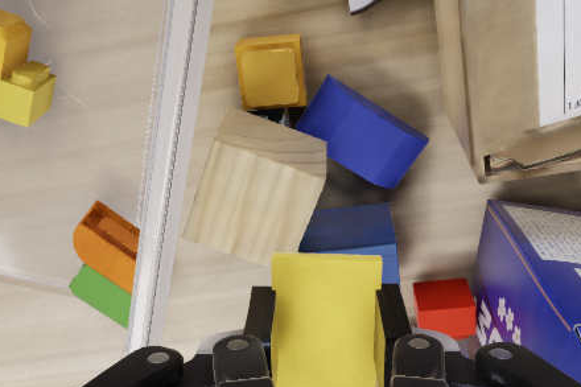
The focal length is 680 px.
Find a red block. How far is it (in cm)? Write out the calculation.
Location: (432, 299)
Endpoints: (414, 312), (475, 307)
Size in the image = √((475 - 414)² + (312 - 307)²) = 61 px
Physical size ≈ 3.4 cm
Distance from the camera = focal length × physical size / size in the image = 680 × 3.4 / 61 = 37.9 cm
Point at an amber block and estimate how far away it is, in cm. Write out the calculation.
Location: (256, 60)
Endpoints: (267, 37), (274, 108)
Size in the image = √((274 - 267)² + (108 - 37)²) = 71 px
Physical size ≈ 3.5 cm
Distance from the camera = focal length × physical size / size in the image = 680 × 3.5 / 71 = 33.5 cm
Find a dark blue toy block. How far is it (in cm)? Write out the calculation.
Location: (375, 131)
Endpoints: (309, 103), (410, 167)
Size in the image = √((410 - 309)² + (167 - 103)²) = 120 px
Physical size ≈ 6.3 cm
Distance from the camera = focal length × physical size / size in the image = 680 × 6.3 / 120 = 35.7 cm
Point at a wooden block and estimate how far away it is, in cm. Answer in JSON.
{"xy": [271, 190], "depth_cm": 29.8}
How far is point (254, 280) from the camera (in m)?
0.416
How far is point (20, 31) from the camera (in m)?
0.333
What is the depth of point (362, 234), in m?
0.356
